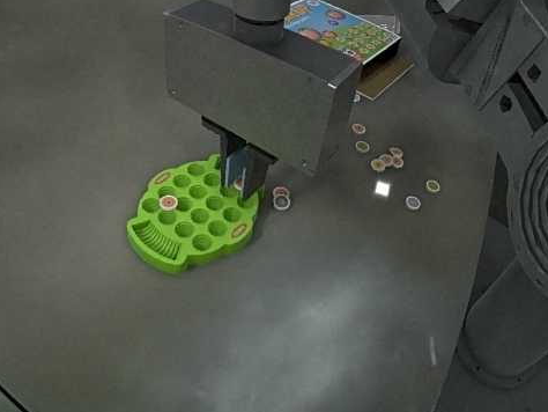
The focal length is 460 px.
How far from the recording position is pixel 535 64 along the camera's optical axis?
13.4 centimetres

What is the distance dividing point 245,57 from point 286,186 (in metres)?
0.202

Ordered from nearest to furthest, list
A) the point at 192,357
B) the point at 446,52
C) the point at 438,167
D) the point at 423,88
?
the point at 446,52, the point at 192,357, the point at 438,167, the point at 423,88

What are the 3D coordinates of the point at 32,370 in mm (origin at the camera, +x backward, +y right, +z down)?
(-316, -186, 138)

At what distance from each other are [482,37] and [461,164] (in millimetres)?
434

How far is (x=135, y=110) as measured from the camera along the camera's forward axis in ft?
1.765

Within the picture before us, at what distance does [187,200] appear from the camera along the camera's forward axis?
17.29 inches

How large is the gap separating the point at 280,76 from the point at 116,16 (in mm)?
530

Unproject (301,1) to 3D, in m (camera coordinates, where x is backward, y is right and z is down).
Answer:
(-0.725, 0.056, -0.342)

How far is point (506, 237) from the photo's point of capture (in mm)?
906

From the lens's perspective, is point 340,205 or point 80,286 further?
point 340,205

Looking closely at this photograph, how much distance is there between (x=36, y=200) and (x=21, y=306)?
124 mm

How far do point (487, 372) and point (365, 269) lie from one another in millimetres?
438

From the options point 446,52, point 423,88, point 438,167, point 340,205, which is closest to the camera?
point 446,52

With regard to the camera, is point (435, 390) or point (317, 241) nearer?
point (435, 390)

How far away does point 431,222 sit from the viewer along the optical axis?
1.589 ft

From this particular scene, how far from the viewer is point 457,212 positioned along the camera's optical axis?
50.0cm

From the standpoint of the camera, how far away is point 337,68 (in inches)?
11.60

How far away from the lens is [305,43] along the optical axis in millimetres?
313

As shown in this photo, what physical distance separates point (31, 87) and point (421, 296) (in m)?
0.544

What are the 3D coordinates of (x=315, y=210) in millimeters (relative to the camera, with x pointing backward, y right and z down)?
(-473, 42, 4)

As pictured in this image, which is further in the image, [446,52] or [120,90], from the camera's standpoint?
[120,90]

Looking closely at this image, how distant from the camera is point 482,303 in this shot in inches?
27.81
